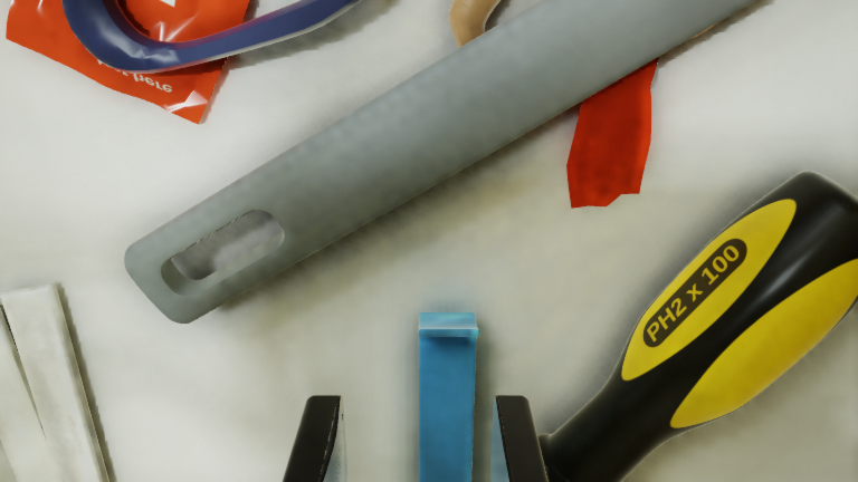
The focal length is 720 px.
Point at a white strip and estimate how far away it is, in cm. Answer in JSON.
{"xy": [59, 370], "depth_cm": 17.1}
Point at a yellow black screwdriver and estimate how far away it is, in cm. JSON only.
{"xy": [715, 369], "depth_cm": 14.4}
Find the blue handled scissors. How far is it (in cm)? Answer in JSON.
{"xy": [153, 56], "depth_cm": 13.7}
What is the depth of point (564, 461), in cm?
16.5
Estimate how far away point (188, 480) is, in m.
0.19
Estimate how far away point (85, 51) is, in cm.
14.5
